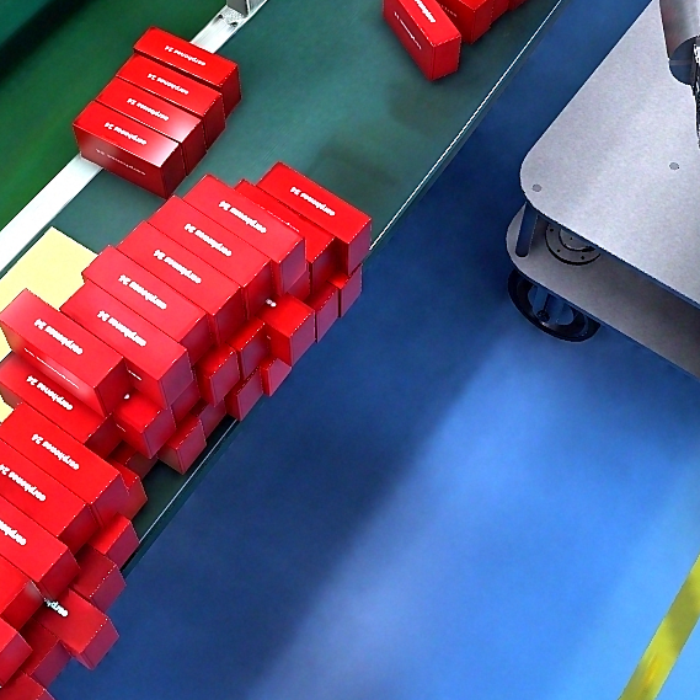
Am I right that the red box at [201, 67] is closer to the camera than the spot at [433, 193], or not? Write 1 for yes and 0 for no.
1
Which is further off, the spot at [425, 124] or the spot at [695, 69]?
spot at [425, 124]
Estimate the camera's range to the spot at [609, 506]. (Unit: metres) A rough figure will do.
1.9
